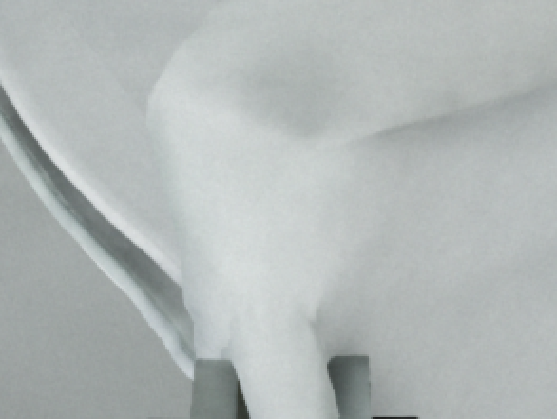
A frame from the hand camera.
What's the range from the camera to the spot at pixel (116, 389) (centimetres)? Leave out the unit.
70.4
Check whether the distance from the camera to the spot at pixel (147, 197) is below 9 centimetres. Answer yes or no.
No
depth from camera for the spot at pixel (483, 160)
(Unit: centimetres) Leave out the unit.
14.1
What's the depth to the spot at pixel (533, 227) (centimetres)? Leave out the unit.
15.3
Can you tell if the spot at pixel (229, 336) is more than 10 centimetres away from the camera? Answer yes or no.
Yes
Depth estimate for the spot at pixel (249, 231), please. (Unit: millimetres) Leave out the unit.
127
